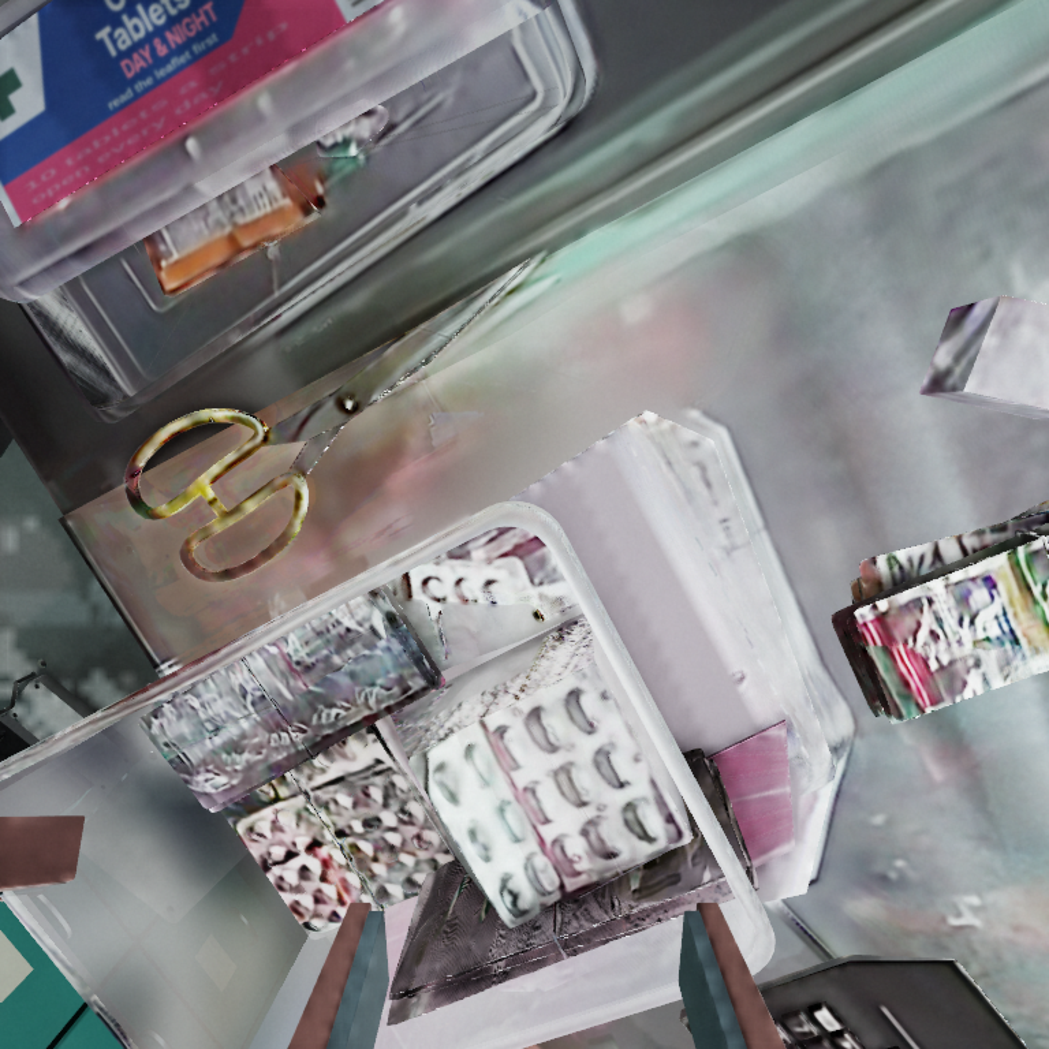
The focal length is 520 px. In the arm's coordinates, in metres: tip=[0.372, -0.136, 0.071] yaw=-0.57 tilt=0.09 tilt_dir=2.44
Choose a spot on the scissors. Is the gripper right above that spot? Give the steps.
Scissors: pixel (413, 358)
Spot straight below the gripper: (547, 738)
Error right in the picture ≈ -0.059 m
Error up in the picture ≈ 0.131 m
Picture right, in the arm's axes = (cos(yaw), sin(yaw)) = (cos(-0.57), sin(-0.57)) = (0.842, -0.540)
Picture up, in the arm's axes = (-sin(yaw), cos(yaw)) = (0.540, 0.842)
Move = error right × picture right + error up × picture up = -0.059 × (0.842, -0.540) + 0.131 × (0.540, 0.842) = (0.021, 0.142) m
New position = tip + move = (0.372, -0.136) + (0.021, 0.142) = (0.393, 0.006) m
Distance to move = √(0.021² + 0.142²) = 0.144 m
Lined up (within 0.02 m)? 0.144 ≥ 0.02, so no
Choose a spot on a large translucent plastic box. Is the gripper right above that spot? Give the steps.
Large translucent plastic box: pixel (140, 952)
Spot straight below the gripper: (547, 738)
Error right in the picture ≈ -0.154 m
Error up in the picture ≈ -0.093 m
Picture right, in the arm's axes = (cos(yaw), sin(yaw)) = (cos(-0.57), sin(-0.57)) = (0.842, -0.540)
Picture up, in the arm's axes = (-sin(yaw), cos(yaw)) = (0.540, 0.842)
Move = error right × picture right + error up × picture up = -0.154 × (0.842, -0.540) + (-0.093) × (0.540, 0.842) = (-0.180, 0.005) m
New position = tip + move = (0.372, -0.136) + (-0.180, 0.005) = (0.192, -0.131) m
Distance to move = √((-0.180)² + 0.005²) = 0.180 m
Lined up (within 0.02 m)? 0.180 ≥ 0.02, so no
